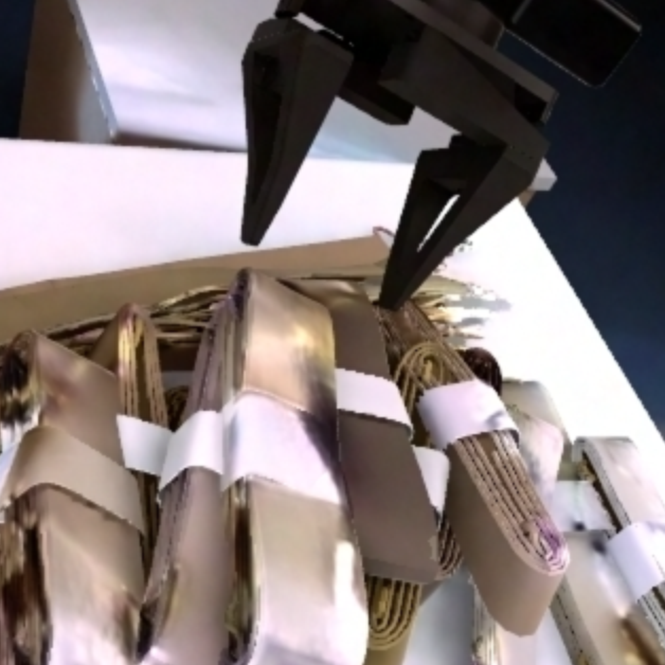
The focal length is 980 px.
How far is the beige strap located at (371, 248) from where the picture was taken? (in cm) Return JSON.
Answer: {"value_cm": 68.1}
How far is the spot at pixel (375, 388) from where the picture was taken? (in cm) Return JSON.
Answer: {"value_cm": 44.0}
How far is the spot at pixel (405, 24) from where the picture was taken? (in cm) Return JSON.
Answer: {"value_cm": 37.6}
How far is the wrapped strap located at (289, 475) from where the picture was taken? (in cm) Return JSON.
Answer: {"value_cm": 35.8}
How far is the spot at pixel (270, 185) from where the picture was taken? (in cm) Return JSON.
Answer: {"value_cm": 37.1}
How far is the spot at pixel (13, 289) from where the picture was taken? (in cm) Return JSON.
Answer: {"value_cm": 53.6}
